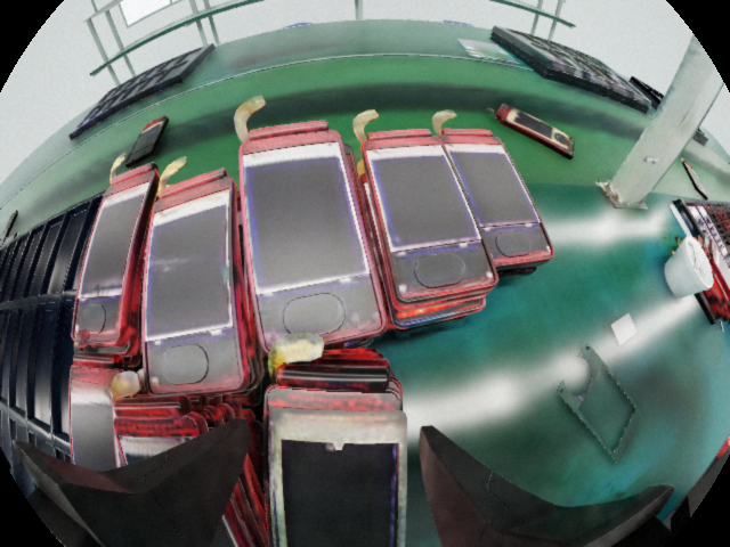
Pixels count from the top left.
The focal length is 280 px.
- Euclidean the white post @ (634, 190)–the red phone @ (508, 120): 7.1 in
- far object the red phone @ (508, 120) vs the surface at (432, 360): the red phone @ (508, 120)
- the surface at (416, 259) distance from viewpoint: 5.2 in
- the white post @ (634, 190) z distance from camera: 8.2 in
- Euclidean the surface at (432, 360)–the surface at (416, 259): 2.9 in
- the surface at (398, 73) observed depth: 14.2 in
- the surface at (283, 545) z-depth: 2.8 in
